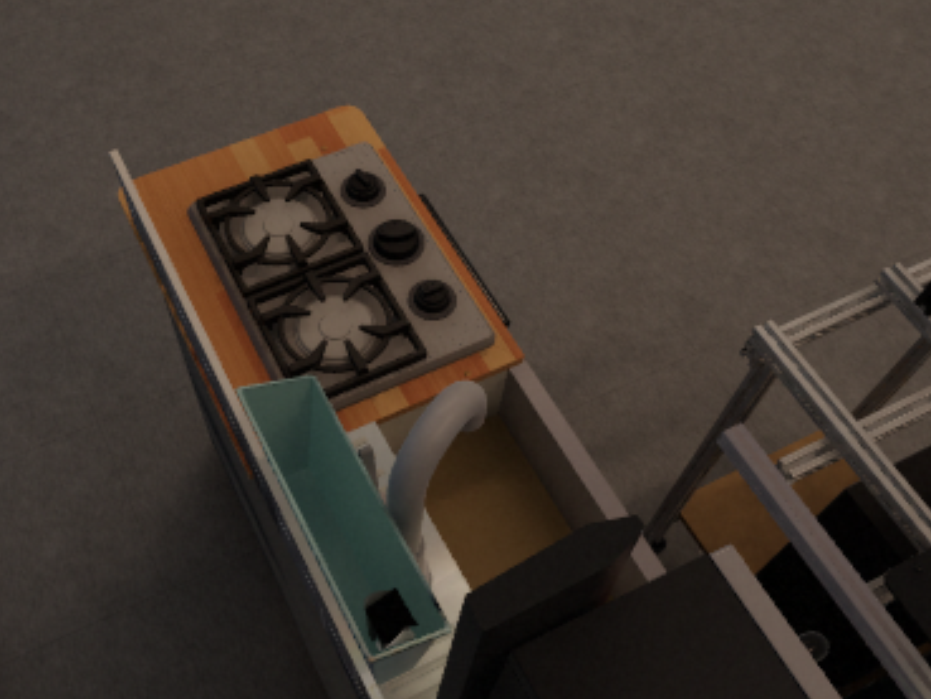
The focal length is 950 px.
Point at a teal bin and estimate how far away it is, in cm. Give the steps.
Location: (346, 518)
Edges: (277, 381), (418, 663)
Span in pixels = sqrt((418 - 277)**2 + (663 - 381)**2) = 315 px
Real span ~ 22.7 cm
Distance = focal length * real span / span in pixels = 950 * 22.7 / 315 = 68.5 cm
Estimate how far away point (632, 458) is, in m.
1.449
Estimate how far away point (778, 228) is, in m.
1.659
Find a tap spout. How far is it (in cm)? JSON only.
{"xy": [425, 435], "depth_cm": 61.2}
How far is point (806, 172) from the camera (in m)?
1.719
